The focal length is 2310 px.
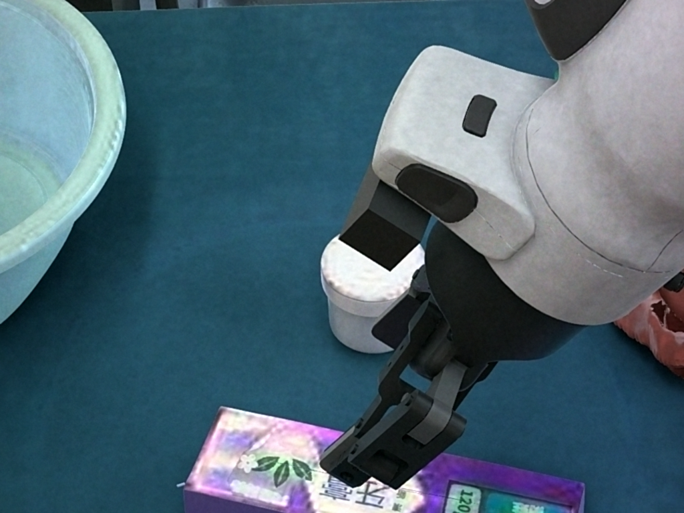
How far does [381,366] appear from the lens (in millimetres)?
1211

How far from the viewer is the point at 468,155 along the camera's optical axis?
2.926 ft

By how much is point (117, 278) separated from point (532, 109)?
1.359 feet

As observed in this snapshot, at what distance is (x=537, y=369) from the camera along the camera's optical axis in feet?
3.963

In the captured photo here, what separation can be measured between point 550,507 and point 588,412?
0.336 ft

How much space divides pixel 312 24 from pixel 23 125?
0.192m

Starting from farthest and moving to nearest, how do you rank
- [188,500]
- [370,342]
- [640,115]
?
[370,342] → [188,500] → [640,115]

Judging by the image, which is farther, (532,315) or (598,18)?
(532,315)

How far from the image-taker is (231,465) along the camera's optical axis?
1.118 m

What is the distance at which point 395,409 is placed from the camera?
3.154 feet

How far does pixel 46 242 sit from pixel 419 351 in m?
0.256

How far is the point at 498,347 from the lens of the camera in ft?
3.102

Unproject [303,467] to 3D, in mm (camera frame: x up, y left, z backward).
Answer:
(-102, 19, -1117)

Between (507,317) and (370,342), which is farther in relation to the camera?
(370,342)

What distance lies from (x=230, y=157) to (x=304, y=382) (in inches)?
6.80

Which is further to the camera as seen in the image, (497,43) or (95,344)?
(497,43)

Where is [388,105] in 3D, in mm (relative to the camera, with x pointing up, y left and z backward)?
(88, -27, -1345)

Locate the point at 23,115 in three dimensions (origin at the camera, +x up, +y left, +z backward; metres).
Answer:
(0.080, 0.181, -1.315)

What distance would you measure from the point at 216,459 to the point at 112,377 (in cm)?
11.3

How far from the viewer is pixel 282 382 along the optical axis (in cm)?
120.5

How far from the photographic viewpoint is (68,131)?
1288 mm

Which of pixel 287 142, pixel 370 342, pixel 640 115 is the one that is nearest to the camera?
pixel 640 115

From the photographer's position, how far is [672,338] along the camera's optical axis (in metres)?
1.184
